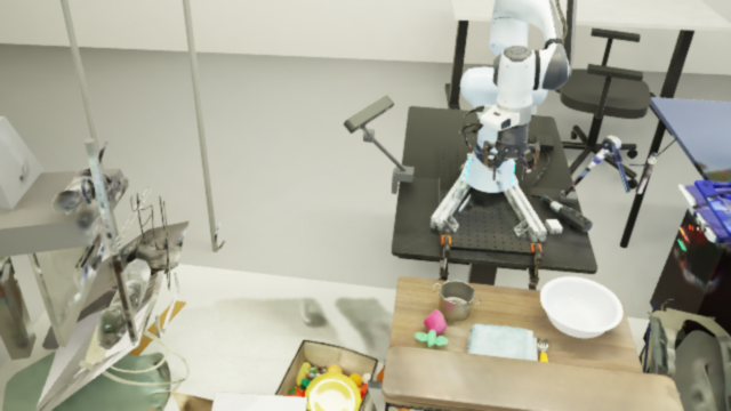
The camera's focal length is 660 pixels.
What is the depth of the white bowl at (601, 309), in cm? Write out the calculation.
Real span ≈ 21.0 cm
Edge pixels: (542, 307), (622, 307)
Span in pixels = 622 − 542 = 80 px
Depth = focal length × real span ÷ span in pixels = 660 × 21.0 ÷ 80 = 173.2 cm
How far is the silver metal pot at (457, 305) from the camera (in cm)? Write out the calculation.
Real span ≈ 11.4 cm
Edge pixels: (456, 280), (456, 321)
Span in pixels = 321 − 280 = 41 px
Depth = focal length × real span ÷ span in pixels = 660 × 11.4 ÷ 41 = 183.5 cm
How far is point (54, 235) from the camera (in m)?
1.863
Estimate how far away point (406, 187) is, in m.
2.237
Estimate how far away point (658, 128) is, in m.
2.838
